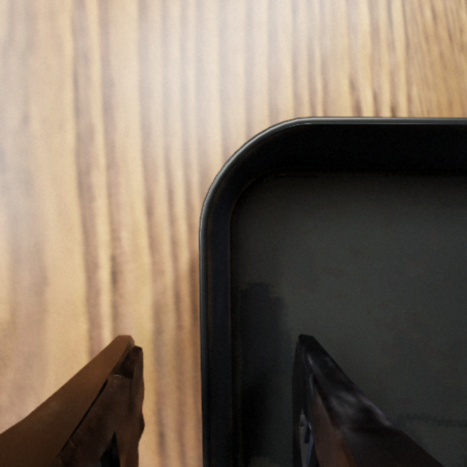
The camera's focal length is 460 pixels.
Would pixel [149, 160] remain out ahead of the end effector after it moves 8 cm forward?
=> nope
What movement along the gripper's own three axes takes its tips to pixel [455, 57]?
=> It needs 7.1 cm right, 5.1 cm up and 7.6 cm forward.
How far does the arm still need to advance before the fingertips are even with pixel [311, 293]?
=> About 3.0 cm along the axis.
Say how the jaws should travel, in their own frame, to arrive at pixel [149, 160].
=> The hand-frame displacement from the fingertips to pixel [149, 160] is 2.2 cm left, 2.5 cm up and 5.6 cm forward.
